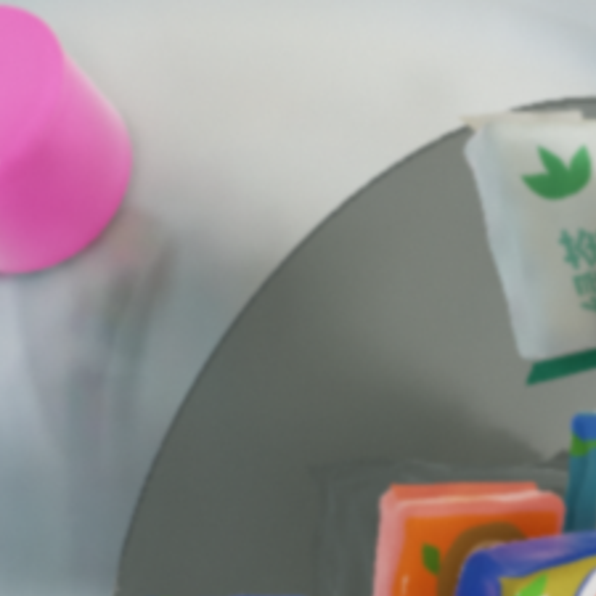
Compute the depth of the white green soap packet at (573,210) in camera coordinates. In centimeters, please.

about 20.4 cm

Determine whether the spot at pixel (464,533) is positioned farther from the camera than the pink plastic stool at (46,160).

no

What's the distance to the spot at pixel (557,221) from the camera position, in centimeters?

about 20.3 cm

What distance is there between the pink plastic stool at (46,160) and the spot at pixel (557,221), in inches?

about 17.0 in

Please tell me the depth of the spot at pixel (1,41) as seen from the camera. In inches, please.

about 17.2 in

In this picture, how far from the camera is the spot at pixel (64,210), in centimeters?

about 54.3 cm

